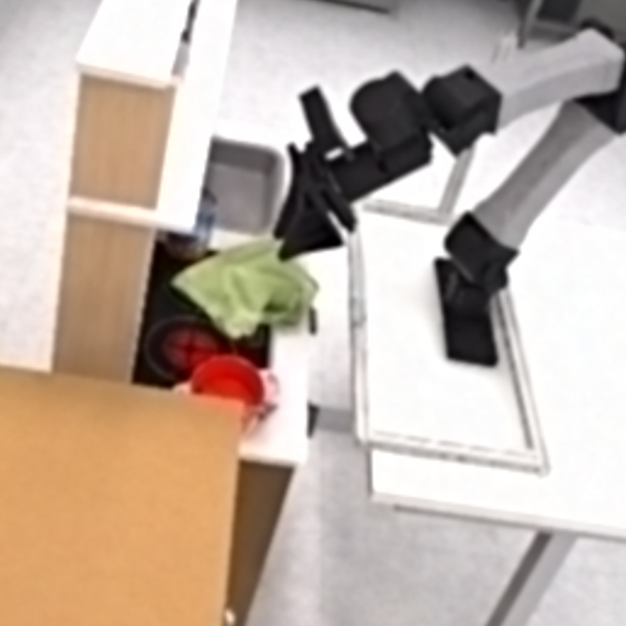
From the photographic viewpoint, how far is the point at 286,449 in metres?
1.11

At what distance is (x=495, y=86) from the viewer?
1.02 metres

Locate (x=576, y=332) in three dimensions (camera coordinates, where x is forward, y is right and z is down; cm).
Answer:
(136.9, 36.8, 2.2)

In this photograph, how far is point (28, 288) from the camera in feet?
6.34

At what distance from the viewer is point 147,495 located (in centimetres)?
85.7

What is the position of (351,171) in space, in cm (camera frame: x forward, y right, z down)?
(103.0, 4.2, -15.4)

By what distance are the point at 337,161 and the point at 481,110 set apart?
0.539 ft

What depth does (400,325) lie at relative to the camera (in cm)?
130.1

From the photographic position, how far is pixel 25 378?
0.92 meters

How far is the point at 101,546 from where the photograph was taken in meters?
0.81

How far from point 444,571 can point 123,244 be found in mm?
976

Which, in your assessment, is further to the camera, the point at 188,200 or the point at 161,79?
the point at 188,200

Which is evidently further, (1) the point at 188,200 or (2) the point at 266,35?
(2) the point at 266,35

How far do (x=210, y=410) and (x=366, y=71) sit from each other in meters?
2.14

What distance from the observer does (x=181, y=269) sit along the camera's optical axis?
1275 mm

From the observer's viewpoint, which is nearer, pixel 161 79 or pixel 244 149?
pixel 161 79

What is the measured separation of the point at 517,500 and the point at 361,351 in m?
0.25
